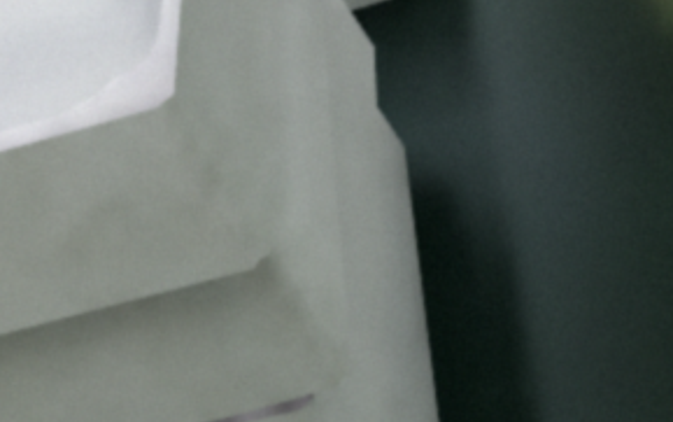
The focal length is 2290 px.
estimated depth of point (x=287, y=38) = 28.7 cm
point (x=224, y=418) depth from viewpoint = 25.6 cm
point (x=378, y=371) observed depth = 28.1 cm
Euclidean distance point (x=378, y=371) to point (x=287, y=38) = 4.3 cm
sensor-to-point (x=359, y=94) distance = 32.2 cm
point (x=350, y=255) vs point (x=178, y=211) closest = point (x=178, y=211)
